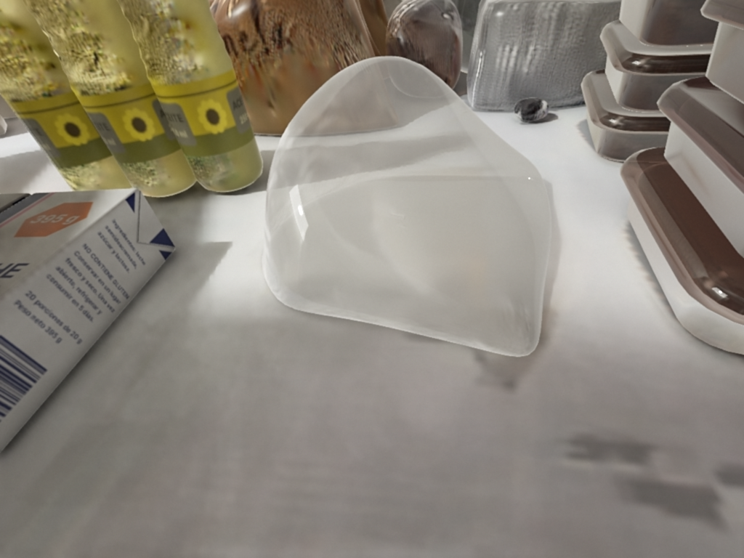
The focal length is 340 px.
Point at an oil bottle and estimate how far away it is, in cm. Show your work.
Pixel: (213, 159)
Opposite edges: (159, 102), (234, 72)
Size in the image = √((234 − 159)² + (102 − 72)²) = 81 px
Actual size ≈ 4.7 cm
Distance from the camera = focal length × actual size / size in the image = 340 × 4.7 / 81 = 19.7 cm
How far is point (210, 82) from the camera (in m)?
0.195
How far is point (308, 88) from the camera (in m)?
0.280
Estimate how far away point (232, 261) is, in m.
0.181
